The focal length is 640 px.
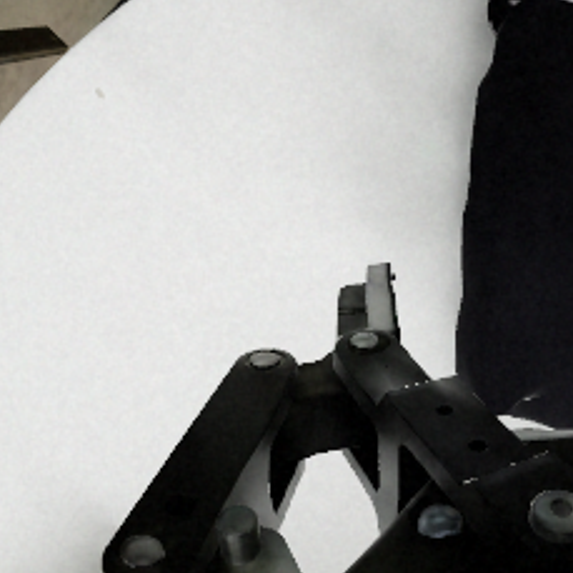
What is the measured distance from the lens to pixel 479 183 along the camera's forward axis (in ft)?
0.628

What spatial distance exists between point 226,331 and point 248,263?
0.094 ft

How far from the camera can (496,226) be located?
190 mm

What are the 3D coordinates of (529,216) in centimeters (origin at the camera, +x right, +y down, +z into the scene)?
(7.4, -2.1, 18.5)

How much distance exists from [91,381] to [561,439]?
0.203 m

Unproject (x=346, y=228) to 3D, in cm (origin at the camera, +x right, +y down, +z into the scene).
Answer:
(2.0, -1.9, 21.5)

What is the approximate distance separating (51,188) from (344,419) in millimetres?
152

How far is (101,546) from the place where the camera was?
0.296 meters

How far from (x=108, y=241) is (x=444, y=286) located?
120mm

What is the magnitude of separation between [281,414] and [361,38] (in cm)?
13.1

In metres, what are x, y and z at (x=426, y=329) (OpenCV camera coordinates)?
(0.050, 0.016, 0.228)

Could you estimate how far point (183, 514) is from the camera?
8.1 cm

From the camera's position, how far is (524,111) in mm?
168

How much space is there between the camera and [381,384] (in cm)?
10.6

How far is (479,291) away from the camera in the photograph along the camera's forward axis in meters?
0.199

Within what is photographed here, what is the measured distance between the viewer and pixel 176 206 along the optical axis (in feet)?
0.715

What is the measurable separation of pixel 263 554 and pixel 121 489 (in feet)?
0.709

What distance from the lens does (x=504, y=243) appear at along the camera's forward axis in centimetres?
18.8
